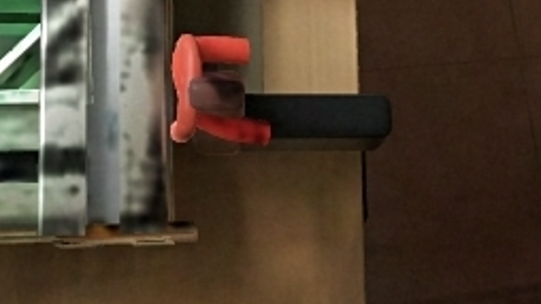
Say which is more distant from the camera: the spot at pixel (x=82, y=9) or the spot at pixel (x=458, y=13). The spot at pixel (x=458, y=13).
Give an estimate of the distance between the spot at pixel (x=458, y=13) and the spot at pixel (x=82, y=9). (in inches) 41.7in.
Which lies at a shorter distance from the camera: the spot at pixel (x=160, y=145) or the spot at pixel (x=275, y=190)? The spot at pixel (x=160, y=145).
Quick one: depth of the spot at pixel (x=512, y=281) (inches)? 46.6in.
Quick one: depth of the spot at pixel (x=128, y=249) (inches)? 12.5in.
